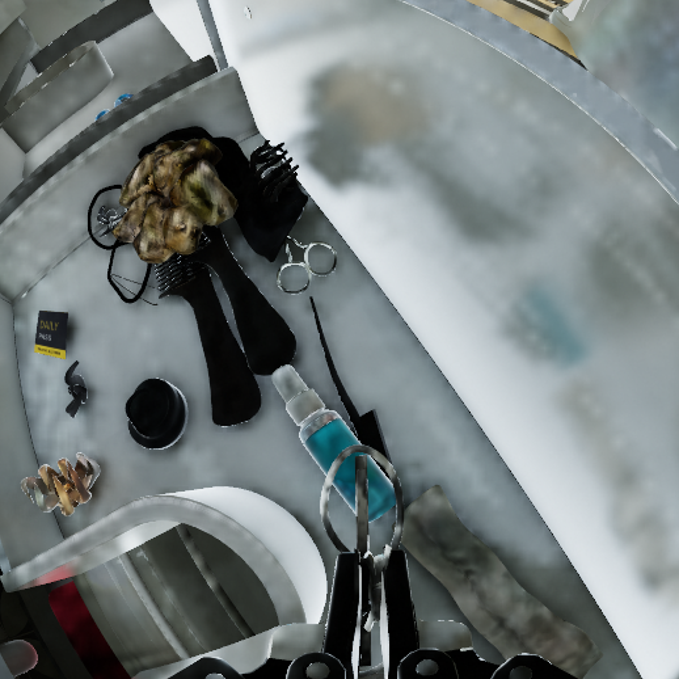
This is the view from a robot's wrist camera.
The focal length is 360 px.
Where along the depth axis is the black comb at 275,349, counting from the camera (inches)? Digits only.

8.9

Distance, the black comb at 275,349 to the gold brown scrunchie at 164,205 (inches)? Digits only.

5.6

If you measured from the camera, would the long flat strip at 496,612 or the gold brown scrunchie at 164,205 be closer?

long flat strip

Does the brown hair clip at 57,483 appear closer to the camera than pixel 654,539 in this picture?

no

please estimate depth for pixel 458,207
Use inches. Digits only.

4.2

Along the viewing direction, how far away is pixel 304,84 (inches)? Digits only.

6.0

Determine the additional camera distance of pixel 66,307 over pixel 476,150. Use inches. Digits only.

7.3

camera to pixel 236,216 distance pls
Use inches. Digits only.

10.2

